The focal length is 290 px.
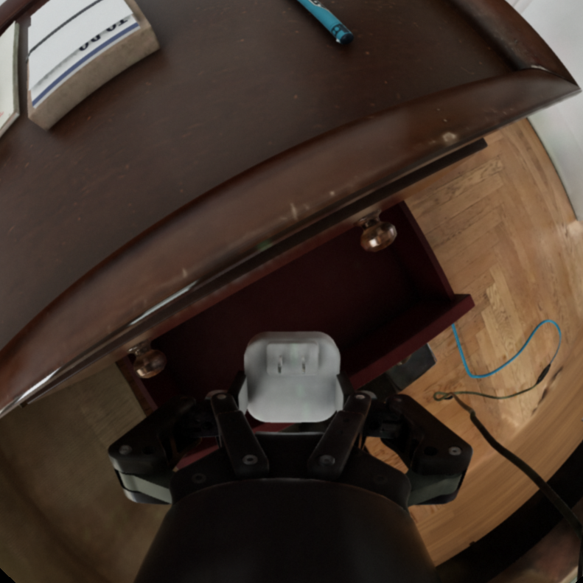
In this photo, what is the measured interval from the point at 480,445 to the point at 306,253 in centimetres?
101.4

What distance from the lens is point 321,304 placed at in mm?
353

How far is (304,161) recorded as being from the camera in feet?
0.279

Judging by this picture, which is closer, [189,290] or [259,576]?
[259,576]

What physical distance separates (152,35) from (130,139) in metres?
0.062

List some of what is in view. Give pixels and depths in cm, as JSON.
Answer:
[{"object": "white power adapter", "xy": [281, 386], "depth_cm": 17.3}, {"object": "brown block", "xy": [106, 68], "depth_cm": 9.4}]

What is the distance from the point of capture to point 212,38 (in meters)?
0.105

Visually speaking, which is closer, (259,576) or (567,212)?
(259,576)

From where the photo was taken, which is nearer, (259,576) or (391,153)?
(259,576)

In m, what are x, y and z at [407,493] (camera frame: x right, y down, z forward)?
(0.038, 0.067, 0.073)

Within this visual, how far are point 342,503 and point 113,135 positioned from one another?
0.529ft

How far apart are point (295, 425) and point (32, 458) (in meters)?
0.578

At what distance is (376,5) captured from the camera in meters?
0.108

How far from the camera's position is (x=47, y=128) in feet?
0.330

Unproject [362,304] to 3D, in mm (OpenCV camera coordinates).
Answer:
(89, 16, 355)

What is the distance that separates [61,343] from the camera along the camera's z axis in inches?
3.07

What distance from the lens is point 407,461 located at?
110 mm

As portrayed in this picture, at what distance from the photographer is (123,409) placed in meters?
0.625
